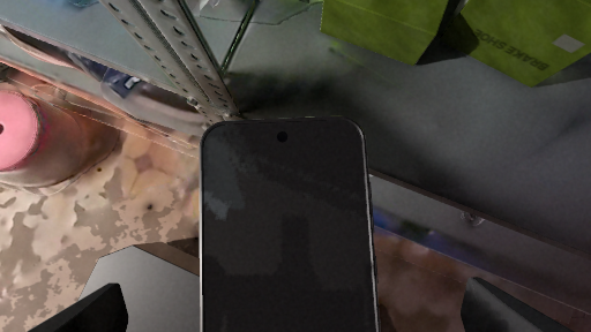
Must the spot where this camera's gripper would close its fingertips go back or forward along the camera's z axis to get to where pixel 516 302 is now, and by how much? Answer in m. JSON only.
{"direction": "back", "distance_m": 0.020}

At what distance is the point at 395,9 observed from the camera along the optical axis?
1.256ft

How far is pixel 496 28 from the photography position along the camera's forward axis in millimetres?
391

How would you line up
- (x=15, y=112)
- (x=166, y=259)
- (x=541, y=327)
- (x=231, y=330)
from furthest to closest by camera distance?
(x=15, y=112), (x=166, y=259), (x=231, y=330), (x=541, y=327)

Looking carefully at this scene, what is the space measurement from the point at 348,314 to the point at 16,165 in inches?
46.37

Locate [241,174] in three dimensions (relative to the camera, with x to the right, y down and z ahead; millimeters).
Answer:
(-23, 4, 165)

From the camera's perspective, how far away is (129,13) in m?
0.27

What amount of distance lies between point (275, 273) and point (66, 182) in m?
1.28

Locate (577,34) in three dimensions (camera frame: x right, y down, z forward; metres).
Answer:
(0.252, -0.118, 0.346)

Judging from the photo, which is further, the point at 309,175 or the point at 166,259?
the point at 166,259

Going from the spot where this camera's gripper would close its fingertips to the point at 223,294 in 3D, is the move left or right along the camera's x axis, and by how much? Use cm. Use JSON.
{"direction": "left", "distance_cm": 2.9}

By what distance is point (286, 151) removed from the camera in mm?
167

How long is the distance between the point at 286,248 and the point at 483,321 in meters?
0.08

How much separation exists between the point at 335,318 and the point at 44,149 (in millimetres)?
1202

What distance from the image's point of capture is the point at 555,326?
7.6 centimetres

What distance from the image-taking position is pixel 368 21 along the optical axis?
39.9cm

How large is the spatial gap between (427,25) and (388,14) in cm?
4.0

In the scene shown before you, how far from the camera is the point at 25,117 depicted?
1.05m

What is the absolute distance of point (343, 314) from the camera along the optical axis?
0.513 feet

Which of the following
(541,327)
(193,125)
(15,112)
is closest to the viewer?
(541,327)

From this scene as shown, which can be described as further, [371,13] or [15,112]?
[15,112]

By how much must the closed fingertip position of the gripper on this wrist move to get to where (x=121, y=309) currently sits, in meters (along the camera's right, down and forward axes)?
(-0.047, 0.003, -0.002)

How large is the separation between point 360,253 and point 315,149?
0.05 meters

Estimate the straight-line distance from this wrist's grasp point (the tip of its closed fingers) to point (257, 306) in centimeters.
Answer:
5.5

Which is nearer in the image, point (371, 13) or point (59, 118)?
point (371, 13)

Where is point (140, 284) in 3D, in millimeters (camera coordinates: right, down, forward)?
(-381, 290, 950)

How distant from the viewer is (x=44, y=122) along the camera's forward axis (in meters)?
1.10
